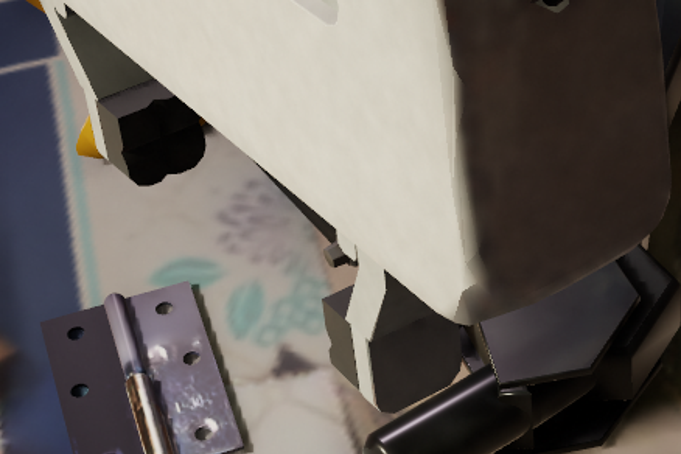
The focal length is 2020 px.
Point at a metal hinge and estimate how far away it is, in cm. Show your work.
Location: (125, 420)
Opposite edges: (60, 408), (214, 359)
Span in pixels = √((214 - 60)² + (408 - 359)²) = 162 px
Actual span ≈ 4.3 cm
Depth = focal length × actual span / span in pixels = 2020 × 4.3 / 162 = 53.6 cm
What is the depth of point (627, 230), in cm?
27.8
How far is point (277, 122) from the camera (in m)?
0.299
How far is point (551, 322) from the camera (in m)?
0.506
